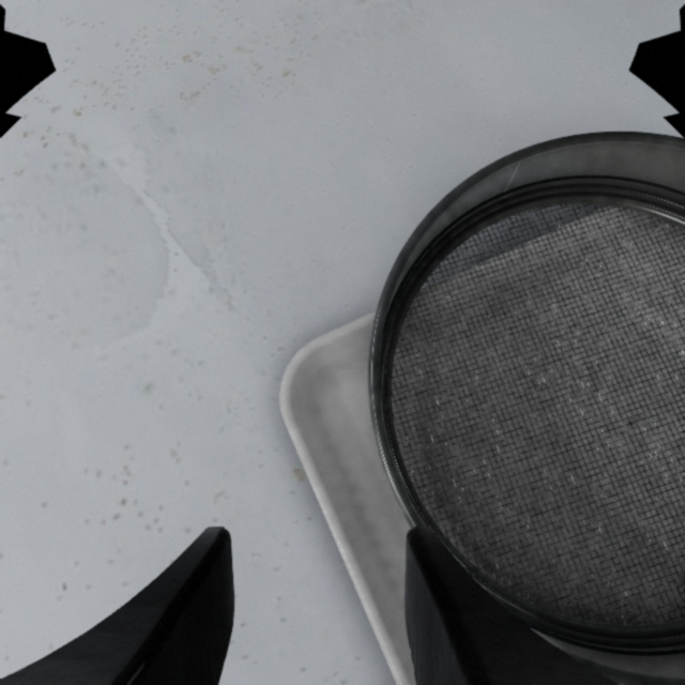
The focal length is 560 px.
Tell me how far into the scene the silver metal sieve at column 486, row 197 sits, measured from the camera. A rough figure will do. Answer in a sentence.
Relative to the camera, the silver metal sieve at column 486, row 197 sits at a depth of 25 centimeters.
Straight-line distance, point column 520, row 545 to the silver metal sieve at column 486, row 197? A rough figure will do. Answer in a sentence.
The estimated distance from the silver metal sieve at column 486, row 197 to point column 520, row 545 is 15 centimeters.
How far off is point column 520, row 545 from whoever took this picture? A rough figure will do. Answer in a sentence.
The z-distance from the camera to point column 520, row 545 is 24 centimeters.
How far back from the lens is point column 683, row 213? A rough figure will do. Answer in a sentence.
Point column 683, row 213 has a depth from the camera of 26 centimeters.
Report the depth value at point column 524, row 658. A rough figure will do. Answer in a sentence.
The distance from the camera to point column 524, row 658 is 8 centimeters.
Please compute the straight-line distance between point column 524, row 658 and point column 683, row 213. A rough figure will do. Answer in a sentence.
In the real scene, point column 524, row 658 and point column 683, row 213 are separated by 25 centimeters, point to point.
Between point column 565, row 676 and point column 463, row 514, how far is it? A rough figure will do. Answer in a sentence.
The distance of point column 463, row 514 from point column 565, row 676 is about 18 centimeters.
How big is the depth gap between point column 463, row 514 and point column 565, row 676? A rough figure will do. Answer in a sentence.
Point column 463, row 514 sits deeper in the scene than point column 565, row 676, by 17 centimeters.
